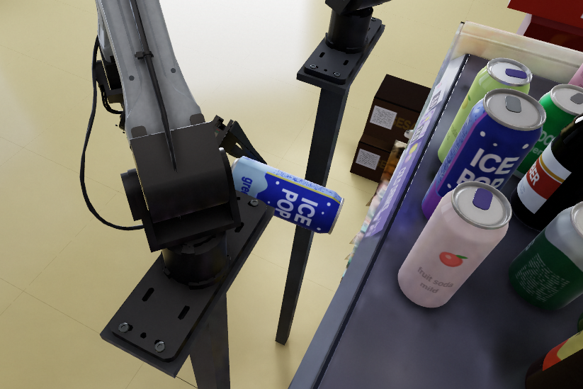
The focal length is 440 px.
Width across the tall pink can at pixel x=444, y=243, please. 5.7 centimetres
